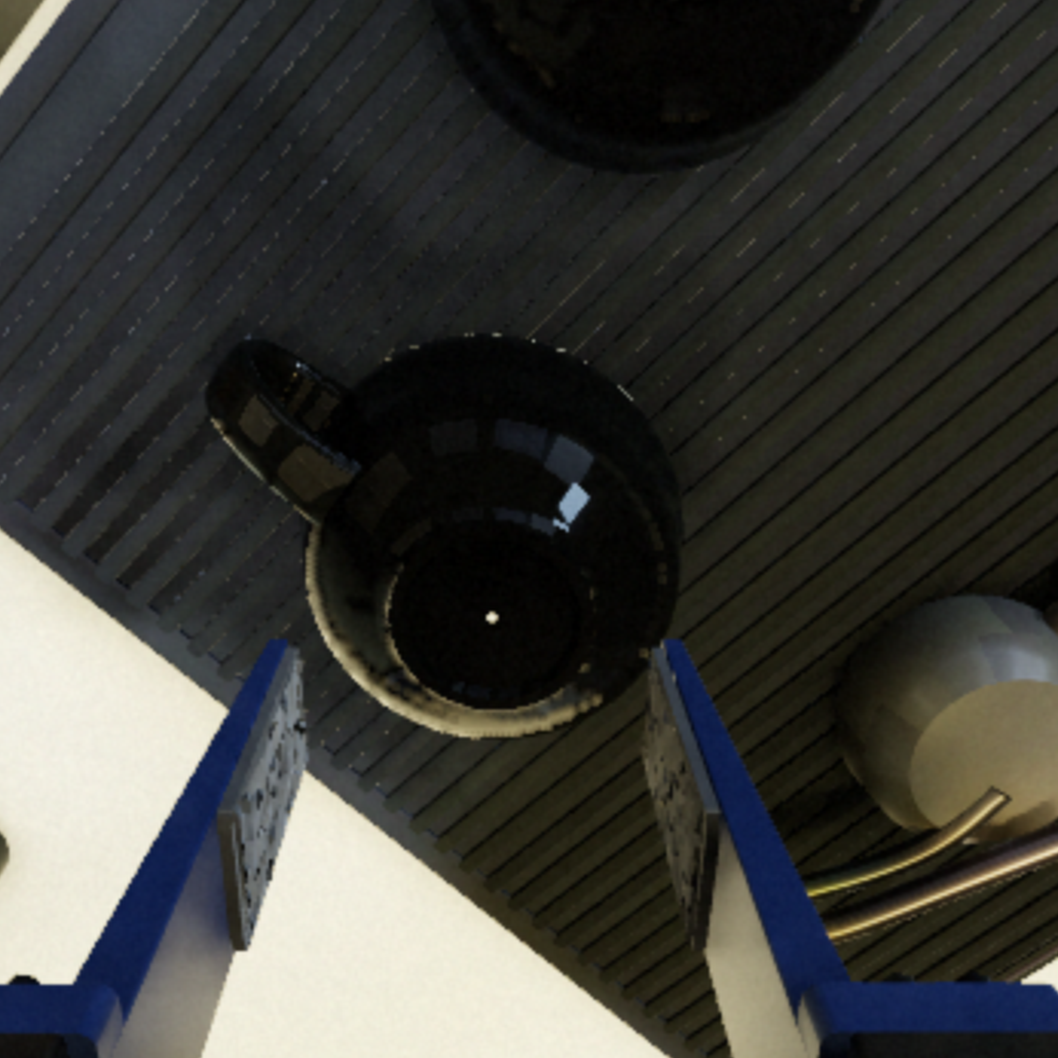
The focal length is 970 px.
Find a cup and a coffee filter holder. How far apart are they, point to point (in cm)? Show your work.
Cup: pixel (509, 594), depth ≈ 21.3 cm
Coffee filter holder: pixel (992, 677), depth ≈ 25.8 cm
Gap across the image ≈ 13.1 cm
Depth gap = 25.8 - 21.3 = 4.5 cm
Straight-line distance = √(gap across the image² + depth gap²) = √(13.1² + 4.5²) = 13.9 cm
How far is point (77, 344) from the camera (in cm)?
25.5
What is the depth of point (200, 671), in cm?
29.3
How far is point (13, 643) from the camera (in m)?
0.298
